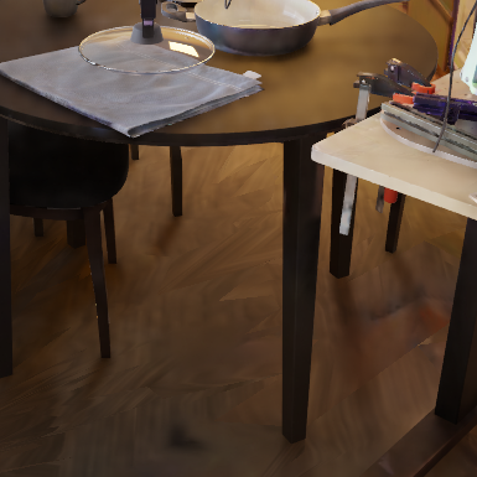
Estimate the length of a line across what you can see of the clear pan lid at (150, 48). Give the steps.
Physical span: about 26.9 cm
Endpoints: (78, 48), (215, 48)
Span in pixels = 215 - 78 = 137 px
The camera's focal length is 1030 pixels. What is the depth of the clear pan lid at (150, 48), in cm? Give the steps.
Depth = focal length * physical span / span in pixels = 1030 * 26.9 / 137 = 202.2 cm
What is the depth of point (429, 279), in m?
2.753
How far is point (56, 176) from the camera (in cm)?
230.5
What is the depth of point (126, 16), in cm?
238.2
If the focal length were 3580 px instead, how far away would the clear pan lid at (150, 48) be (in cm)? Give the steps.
Depth = focal length * physical span / span in pixels = 3580 * 26.9 / 137 = 702.9 cm
